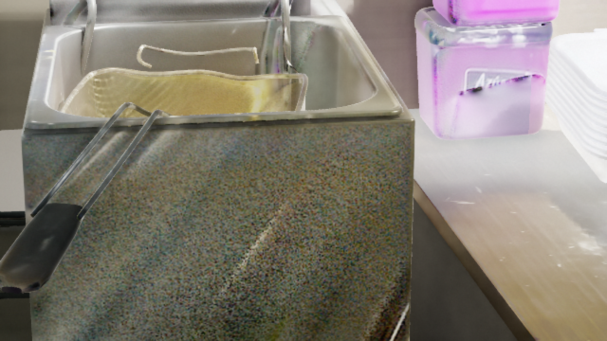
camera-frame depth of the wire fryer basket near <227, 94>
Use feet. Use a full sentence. The wire fryer basket near <227, 94> sits 4.5ft from the camera.
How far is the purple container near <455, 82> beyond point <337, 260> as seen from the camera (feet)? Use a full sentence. The depth of the purple container near <455, 82> exceeds that of point <337, 260> by 1.3ft.
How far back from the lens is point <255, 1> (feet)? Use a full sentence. Looking through the camera, point <255, 1> is about 4.6ft away.
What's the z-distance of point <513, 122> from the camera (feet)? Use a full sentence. Measured from the camera, point <513, 122> is 5.1ft away.
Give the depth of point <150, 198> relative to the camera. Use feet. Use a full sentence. The camera is separated from point <150, 198> by 3.7ft.
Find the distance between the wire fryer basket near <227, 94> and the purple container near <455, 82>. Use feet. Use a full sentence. From the wire fryer basket near <227, 94> to the purple container near <455, 82> it is 0.9ft.
